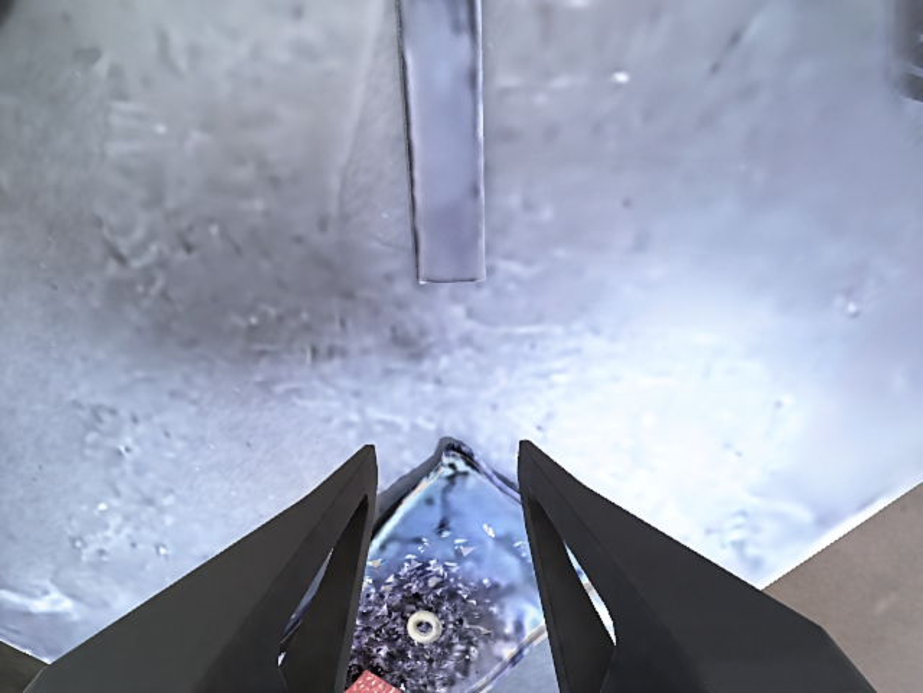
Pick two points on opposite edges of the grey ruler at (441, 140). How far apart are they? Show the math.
True size: about 2.7 cm
Edge pixels: (408, 141), (482, 140)
Apparent size = sqrt((482 - 408)^2 + (141 - 140)^2) = 74 px
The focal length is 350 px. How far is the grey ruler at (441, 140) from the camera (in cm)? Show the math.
Distance from the camera = focal length * true size / apparent size = 350 * 2.7 / 74 = 12.8 cm
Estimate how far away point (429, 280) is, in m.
0.139
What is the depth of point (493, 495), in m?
0.164
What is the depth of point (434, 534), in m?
0.170
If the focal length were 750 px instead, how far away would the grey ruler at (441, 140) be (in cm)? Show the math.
Distance from the camera = focal length * true size / apparent size = 750 * 2.7 / 74 = 27.4 cm
